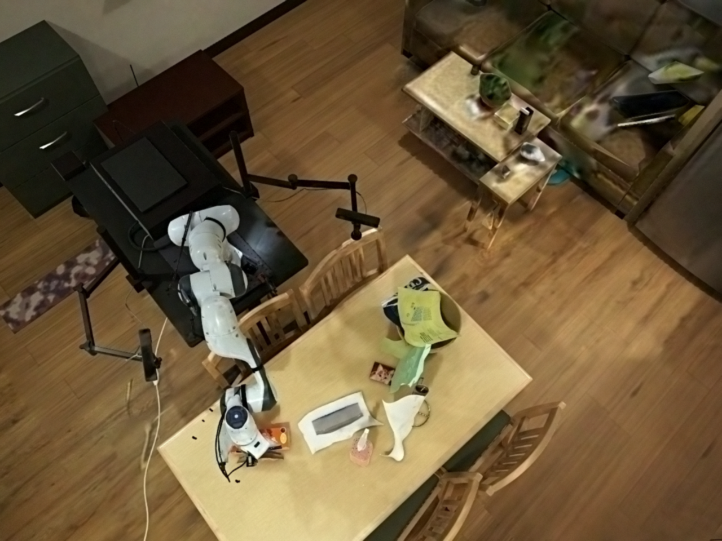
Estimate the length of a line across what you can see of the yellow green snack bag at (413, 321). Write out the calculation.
Physical size ≈ 25.8 cm
Edges: (399, 286), (423, 347)
Size in pixels = √((423 − 399)² + (347 − 286)²) = 66 px
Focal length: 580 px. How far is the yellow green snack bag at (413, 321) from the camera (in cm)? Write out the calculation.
Depth = focal length × physical size / size in pixels = 580 × 25.8 / 66 = 226.7 cm
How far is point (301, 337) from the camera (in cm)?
240.4
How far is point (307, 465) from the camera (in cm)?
217.4
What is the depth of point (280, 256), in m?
2.474
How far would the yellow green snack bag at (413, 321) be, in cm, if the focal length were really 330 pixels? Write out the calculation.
Depth = focal length × physical size / size in pixels = 330 × 25.8 / 66 = 129.0 cm
